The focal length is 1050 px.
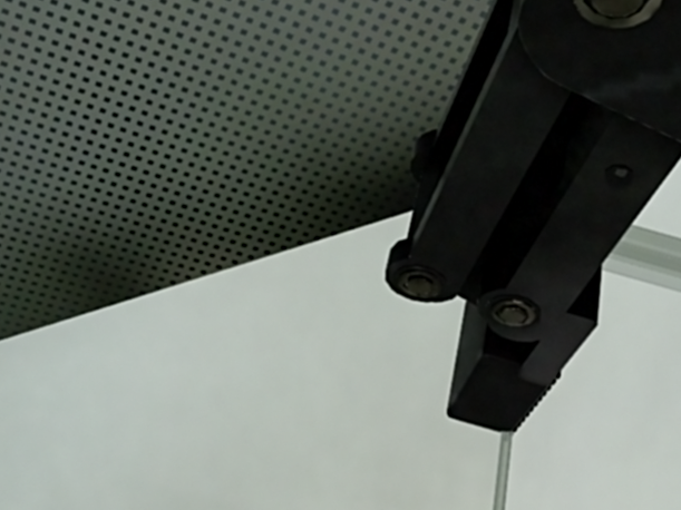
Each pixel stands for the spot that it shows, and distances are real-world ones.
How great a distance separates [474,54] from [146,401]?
209 millimetres

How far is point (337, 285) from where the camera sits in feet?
0.944

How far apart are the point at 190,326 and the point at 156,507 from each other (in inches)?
2.01

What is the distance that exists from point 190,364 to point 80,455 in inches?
1.54

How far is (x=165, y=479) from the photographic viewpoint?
0.278m

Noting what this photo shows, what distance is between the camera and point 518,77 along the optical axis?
8.3cm

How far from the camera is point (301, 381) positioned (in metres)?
0.278

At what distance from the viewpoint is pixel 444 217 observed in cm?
9.8

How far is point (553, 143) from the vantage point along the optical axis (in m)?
0.109

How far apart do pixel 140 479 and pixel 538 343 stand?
191 millimetres

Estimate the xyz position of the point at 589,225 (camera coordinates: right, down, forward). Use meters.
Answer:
(0.022, -0.003, 0.095)

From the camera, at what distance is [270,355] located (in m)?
0.285

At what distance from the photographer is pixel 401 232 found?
11.37 inches

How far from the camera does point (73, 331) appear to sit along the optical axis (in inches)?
12.19

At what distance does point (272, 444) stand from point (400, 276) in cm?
17.4

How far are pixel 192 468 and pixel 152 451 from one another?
0.014m

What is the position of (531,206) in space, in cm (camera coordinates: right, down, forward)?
(2.0, -0.5, 11.2)

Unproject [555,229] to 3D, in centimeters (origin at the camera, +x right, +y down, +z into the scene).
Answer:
(1.9, -0.2, 9.6)
